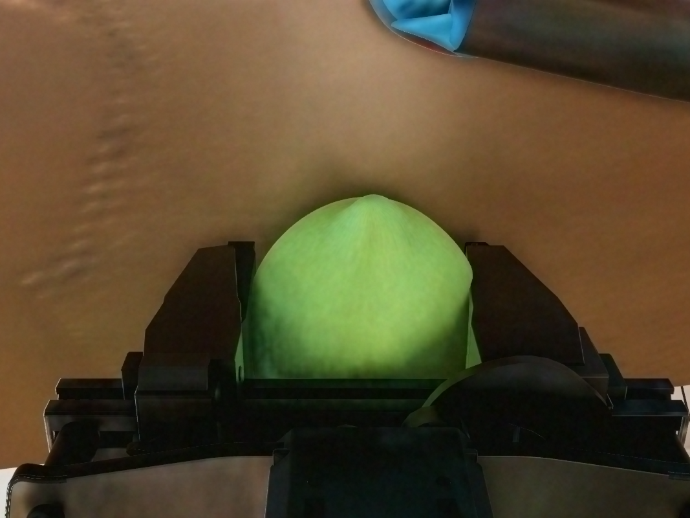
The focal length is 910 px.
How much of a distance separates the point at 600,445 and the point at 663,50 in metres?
0.06

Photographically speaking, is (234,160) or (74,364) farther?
(74,364)

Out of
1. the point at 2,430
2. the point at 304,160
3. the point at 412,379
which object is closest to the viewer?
the point at 412,379

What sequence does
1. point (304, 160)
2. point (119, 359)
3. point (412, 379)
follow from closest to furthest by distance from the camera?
point (412, 379), point (304, 160), point (119, 359)

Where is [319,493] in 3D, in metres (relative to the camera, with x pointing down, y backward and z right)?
(0.029, -0.112, -0.003)

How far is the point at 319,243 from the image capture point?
150mm

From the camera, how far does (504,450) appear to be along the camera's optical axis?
122 mm

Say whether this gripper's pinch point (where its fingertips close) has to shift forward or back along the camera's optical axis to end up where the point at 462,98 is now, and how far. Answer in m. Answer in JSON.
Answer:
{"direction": "back", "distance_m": 0.026}

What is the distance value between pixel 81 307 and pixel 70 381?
0.06 m

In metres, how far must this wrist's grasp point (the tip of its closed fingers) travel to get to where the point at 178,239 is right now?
0.04

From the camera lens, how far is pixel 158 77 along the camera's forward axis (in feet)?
0.51

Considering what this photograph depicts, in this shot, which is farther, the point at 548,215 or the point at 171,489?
the point at 548,215

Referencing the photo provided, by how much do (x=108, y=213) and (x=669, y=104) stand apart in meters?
0.11

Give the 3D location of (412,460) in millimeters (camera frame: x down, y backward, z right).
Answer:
(26, -118, 9)

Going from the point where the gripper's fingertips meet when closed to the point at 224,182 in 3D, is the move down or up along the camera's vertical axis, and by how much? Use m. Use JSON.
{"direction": "up", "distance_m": 0.022}

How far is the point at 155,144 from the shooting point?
16.6 cm

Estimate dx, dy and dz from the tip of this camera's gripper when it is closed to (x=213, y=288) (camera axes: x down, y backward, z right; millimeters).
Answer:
(-2, 29, -26)

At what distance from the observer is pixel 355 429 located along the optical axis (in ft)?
0.41

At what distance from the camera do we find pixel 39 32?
5.82 inches

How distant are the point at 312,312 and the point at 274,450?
32mm

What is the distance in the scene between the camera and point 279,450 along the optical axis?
0.12 m

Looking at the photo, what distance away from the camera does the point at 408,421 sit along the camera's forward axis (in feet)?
0.42

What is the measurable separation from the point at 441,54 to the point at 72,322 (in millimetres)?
106

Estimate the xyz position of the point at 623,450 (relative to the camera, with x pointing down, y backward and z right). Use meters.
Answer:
(0.030, -0.142, 0.043)

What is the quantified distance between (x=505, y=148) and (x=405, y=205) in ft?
0.08

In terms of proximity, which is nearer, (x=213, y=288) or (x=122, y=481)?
(x=122, y=481)

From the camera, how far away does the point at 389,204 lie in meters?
0.14
